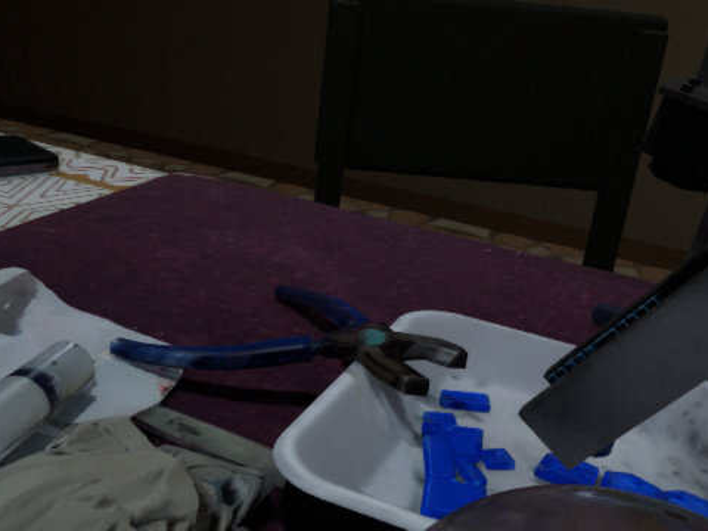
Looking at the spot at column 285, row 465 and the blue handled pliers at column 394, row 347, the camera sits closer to the spot at column 285, row 465.
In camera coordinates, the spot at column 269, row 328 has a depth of 41.4 centimeters.
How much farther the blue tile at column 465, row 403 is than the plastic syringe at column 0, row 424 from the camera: 8.2 centimeters.
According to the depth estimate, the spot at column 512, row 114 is 116.1 centimeters from the camera.
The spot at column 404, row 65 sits 112.9 centimeters from the camera.
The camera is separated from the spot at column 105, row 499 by 23.1 centimeters.
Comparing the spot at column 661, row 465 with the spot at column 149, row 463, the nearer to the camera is the spot at column 149, row 463.
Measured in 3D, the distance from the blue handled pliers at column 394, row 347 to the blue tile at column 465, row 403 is 3.9 centimeters.
